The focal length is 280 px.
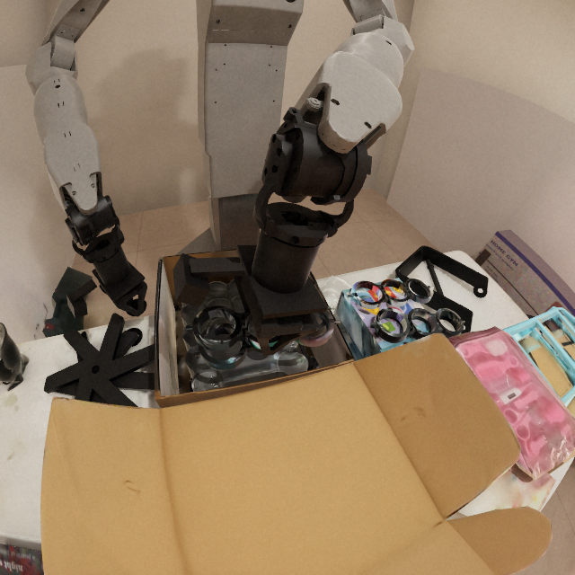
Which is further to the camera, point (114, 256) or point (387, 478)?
point (114, 256)

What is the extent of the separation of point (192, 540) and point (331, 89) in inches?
15.29

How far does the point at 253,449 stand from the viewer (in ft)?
0.833

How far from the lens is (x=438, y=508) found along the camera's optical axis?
195mm

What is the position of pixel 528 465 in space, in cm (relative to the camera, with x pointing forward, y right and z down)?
(20.3, 29.4, 21.7)

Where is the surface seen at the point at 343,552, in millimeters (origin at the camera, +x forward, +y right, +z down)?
(165, 49, 230)

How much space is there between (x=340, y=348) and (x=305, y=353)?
0.090 m

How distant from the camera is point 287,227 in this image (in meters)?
0.228

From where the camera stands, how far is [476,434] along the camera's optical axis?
0.228m

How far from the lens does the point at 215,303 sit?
463mm

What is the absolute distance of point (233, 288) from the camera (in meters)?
0.491

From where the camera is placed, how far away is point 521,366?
0.333 meters

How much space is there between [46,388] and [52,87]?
21.21 inches

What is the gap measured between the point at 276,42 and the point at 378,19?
0.768ft

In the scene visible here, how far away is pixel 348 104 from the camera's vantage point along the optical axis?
0.179 metres

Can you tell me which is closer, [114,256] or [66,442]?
[66,442]

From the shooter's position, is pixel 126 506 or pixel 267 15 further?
pixel 267 15
